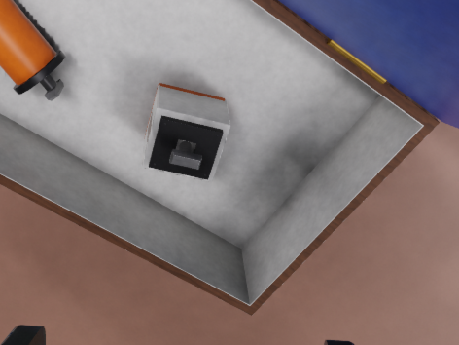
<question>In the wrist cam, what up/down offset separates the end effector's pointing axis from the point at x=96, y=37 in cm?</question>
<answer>9.5 cm up.</answer>
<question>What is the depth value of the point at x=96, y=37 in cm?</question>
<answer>37.0 cm.</answer>
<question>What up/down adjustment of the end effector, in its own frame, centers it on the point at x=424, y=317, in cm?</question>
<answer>14.9 cm down.</answer>
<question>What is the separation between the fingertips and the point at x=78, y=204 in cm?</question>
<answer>22.1 cm.</answer>
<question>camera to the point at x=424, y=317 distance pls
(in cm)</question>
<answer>54.2 cm.</answer>
